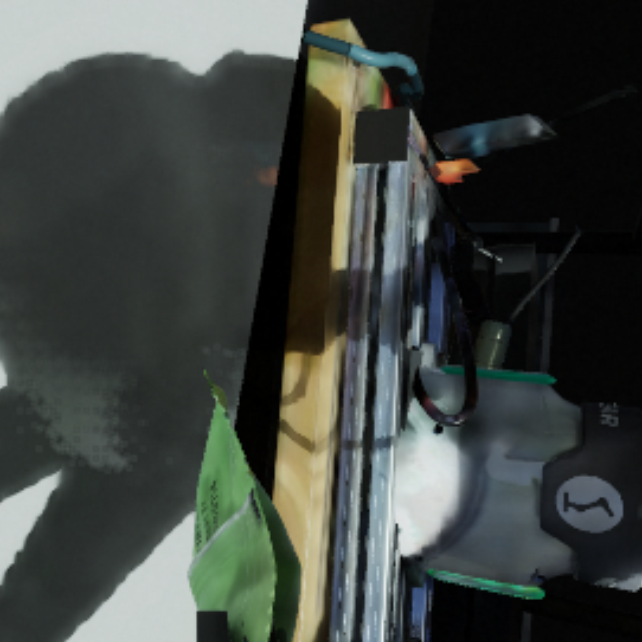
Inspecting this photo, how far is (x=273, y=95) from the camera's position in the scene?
32.7 cm

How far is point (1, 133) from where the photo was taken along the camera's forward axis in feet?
0.50

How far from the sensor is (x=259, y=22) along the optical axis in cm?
30.4

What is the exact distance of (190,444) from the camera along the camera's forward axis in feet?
0.87

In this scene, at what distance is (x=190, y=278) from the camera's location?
0.838 feet

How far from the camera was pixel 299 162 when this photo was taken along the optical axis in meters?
0.46

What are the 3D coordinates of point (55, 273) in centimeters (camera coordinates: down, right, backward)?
(-1.5, -8.2, -17.6)

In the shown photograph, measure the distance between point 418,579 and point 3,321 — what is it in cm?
41.4

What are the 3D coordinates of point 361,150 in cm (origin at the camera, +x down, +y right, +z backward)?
(-12.1, 2.0, -45.5)

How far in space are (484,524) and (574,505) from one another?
54 millimetres

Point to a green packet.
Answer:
[235, 505]

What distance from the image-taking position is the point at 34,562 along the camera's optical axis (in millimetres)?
175

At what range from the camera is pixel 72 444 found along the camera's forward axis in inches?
7.43
